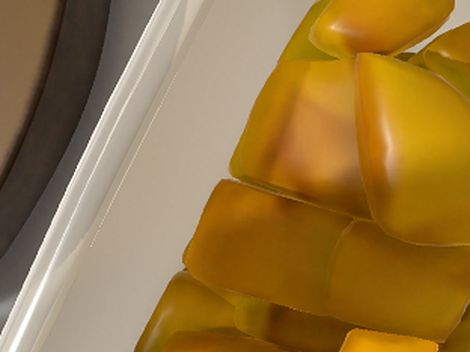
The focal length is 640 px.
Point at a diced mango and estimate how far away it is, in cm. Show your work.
Location: (271, 251)
Edges: (198, 224), (328, 265)
Span in the image = √((328 - 198)² + (265 - 224)²) = 136 px
True span ≈ 3.0 cm
Depth = focal length · true span / span in the image = 640 · 3.0 / 136 = 14.1 cm
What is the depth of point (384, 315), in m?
0.131
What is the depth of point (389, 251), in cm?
12.6
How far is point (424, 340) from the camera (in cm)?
13.0
